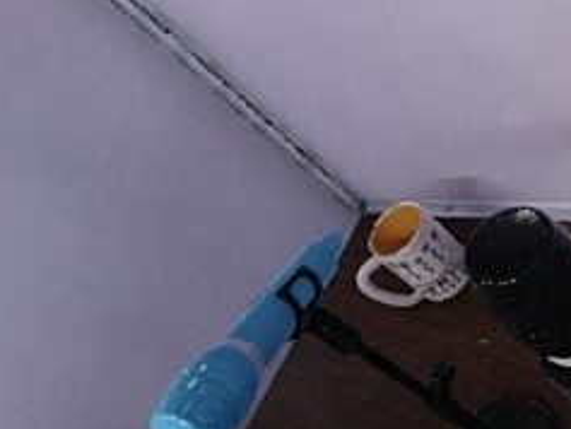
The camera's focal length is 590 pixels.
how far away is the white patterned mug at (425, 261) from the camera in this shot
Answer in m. Close to 0.727 metres.
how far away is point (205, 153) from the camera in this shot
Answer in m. Close to 0.966 metres.
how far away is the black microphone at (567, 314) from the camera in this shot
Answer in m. Close to 0.204 metres.
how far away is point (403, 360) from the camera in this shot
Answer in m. Close to 0.769 metres.
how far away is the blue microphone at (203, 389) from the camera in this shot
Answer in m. Close to 0.324 metres.
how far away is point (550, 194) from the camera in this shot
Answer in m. Close to 0.741 metres.
